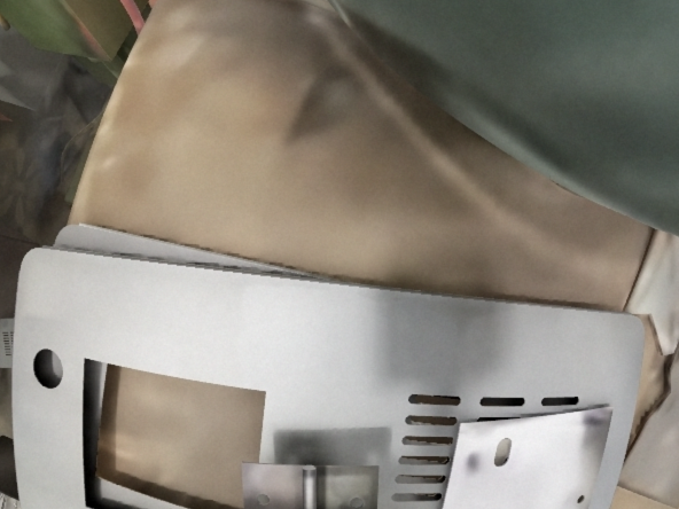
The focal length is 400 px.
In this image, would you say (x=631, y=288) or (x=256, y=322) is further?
(x=631, y=288)

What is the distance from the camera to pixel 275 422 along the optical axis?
13.0cm

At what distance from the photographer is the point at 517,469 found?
13.1 centimetres

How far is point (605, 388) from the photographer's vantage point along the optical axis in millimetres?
141

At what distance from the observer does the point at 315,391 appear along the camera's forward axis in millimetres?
132

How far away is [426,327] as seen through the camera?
0.138 meters

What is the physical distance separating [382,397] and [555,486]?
0.290ft

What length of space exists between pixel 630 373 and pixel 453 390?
0.297 feet

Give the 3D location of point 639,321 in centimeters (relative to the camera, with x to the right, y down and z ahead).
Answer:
(13.7, 2.9, 14.7)

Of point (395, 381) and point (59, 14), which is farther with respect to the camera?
point (59, 14)

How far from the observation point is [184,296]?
0.133 meters

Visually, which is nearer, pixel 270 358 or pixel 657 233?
pixel 270 358

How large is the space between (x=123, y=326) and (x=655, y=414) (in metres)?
0.257

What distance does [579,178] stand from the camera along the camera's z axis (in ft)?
0.222

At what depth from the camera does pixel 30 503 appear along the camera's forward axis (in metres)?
0.116

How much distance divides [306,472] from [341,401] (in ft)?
0.114

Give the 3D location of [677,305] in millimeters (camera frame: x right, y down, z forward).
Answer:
(187, 26, 166)
